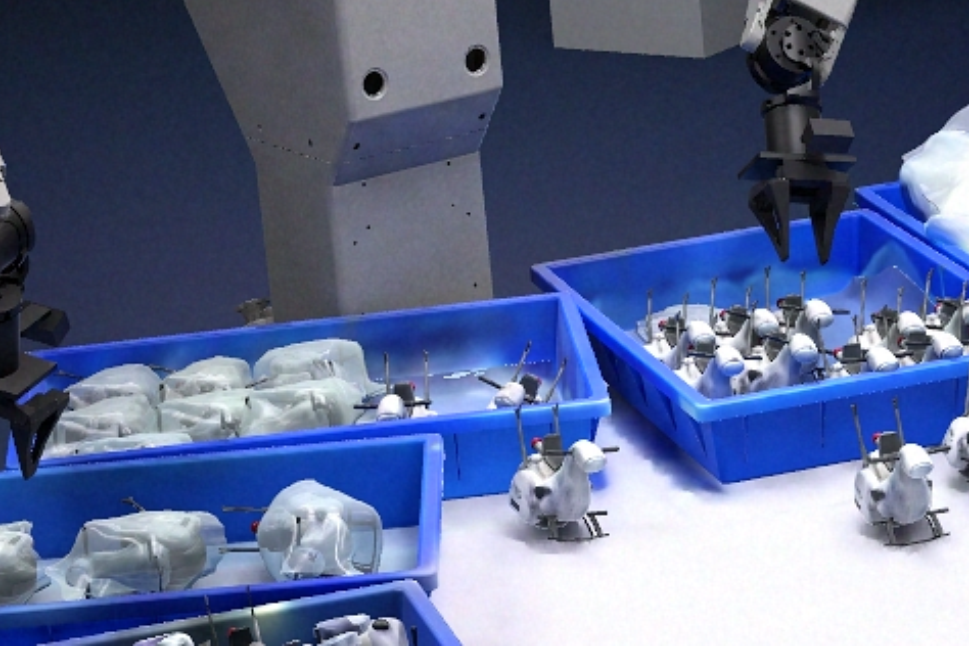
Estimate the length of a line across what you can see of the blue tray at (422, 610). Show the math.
True size ≈ 15.7 cm
Edges: (256, 613), (441, 613)
Size in pixels = 441 − 256 = 185 px
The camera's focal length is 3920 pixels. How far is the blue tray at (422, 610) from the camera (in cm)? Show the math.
Depth = focal length × true size / size in pixels = 3920 × 15.7 / 185 = 332.7 cm
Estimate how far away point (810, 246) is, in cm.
416.7
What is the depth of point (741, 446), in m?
3.623
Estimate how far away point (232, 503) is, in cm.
357.7
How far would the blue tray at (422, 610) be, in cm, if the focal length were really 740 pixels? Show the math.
Depth = focal length × true size / size in pixels = 740 × 15.7 / 185 = 62.8 cm
